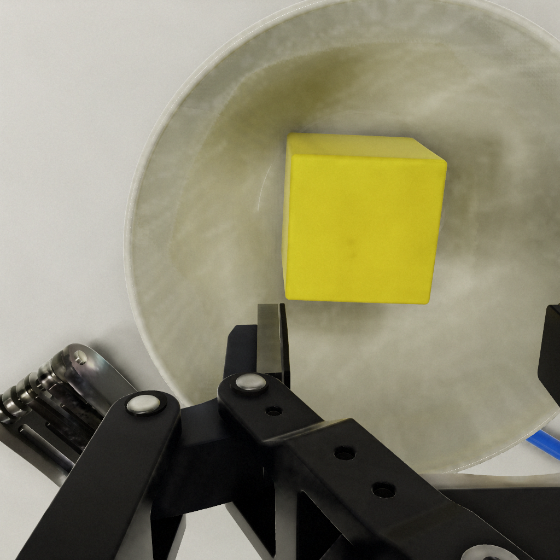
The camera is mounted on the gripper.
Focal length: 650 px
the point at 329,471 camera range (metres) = 0.086
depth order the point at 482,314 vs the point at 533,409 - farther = point at 482,314
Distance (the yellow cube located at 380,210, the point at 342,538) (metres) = 0.138
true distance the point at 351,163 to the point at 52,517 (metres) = 0.145
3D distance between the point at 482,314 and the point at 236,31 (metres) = 0.141
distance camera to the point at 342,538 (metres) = 0.084
